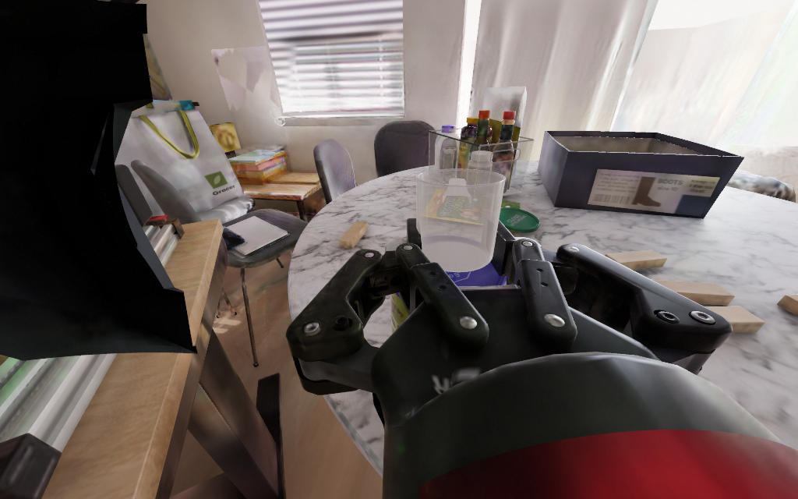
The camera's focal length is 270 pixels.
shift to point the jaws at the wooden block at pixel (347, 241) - Left 4.6 inches, down 5.3 inches.
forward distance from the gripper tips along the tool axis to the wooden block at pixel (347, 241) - 9.5 inches.
